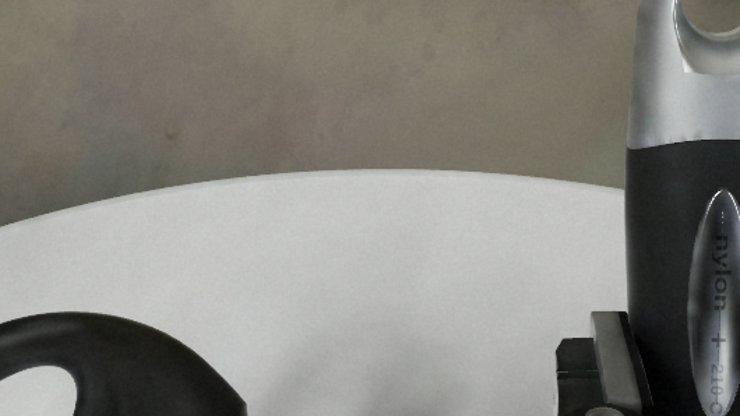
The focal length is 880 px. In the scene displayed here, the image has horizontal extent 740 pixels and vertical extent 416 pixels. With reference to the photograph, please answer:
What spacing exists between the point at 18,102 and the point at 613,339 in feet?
3.67

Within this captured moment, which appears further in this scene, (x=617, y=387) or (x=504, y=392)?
(x=504, y=392)

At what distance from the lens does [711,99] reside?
12.7 centimetres

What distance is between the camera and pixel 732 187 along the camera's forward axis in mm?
129

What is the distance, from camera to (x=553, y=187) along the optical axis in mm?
287

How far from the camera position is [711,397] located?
138 millimetres

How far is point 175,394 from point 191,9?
0.99 metres

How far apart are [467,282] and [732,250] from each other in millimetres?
161

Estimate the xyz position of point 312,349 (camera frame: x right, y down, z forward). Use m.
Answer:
(-0.018, 0.046, 0.294)

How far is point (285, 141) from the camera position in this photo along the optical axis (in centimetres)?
107.7

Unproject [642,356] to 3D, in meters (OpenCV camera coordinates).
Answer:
(0.046, 0.025, 0.145)

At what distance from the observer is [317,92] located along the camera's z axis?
1079 millimetres

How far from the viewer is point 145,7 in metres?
1.13

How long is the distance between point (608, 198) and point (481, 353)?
66 millimetres

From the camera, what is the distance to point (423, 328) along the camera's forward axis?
28.8cm

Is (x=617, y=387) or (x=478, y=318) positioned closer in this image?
(x=617, y=387)
